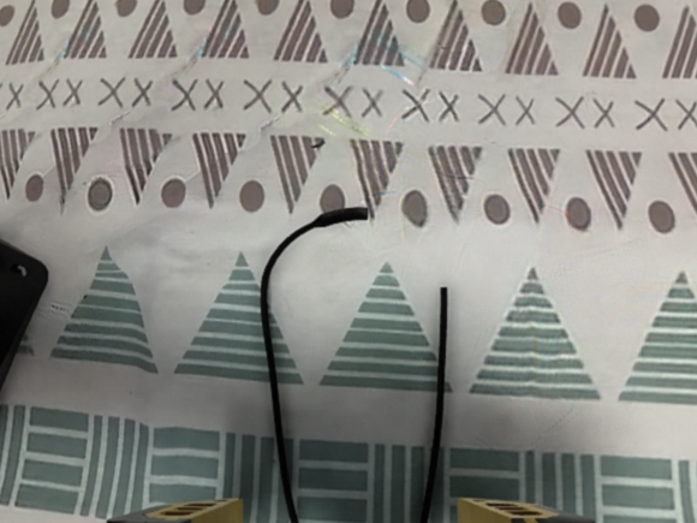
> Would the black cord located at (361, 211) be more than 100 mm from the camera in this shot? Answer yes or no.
Yes.
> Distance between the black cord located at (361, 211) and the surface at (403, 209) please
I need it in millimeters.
24
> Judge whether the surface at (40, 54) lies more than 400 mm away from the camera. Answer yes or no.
No.
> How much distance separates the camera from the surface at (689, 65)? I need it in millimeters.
236
